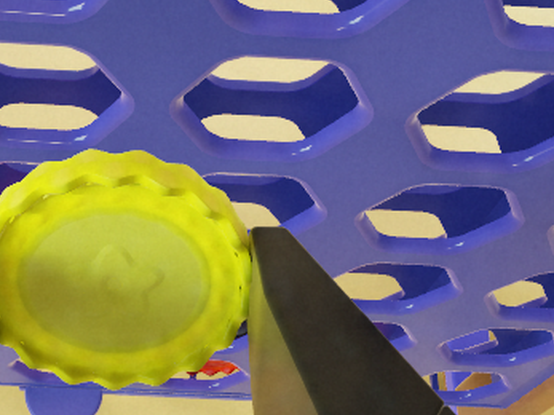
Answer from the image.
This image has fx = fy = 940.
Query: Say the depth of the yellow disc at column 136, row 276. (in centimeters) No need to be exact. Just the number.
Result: 10
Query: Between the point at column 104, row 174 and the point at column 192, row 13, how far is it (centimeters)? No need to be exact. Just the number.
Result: 3
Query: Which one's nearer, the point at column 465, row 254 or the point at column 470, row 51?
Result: point at column 470, row 51
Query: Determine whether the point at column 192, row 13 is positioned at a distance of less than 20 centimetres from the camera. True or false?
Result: true
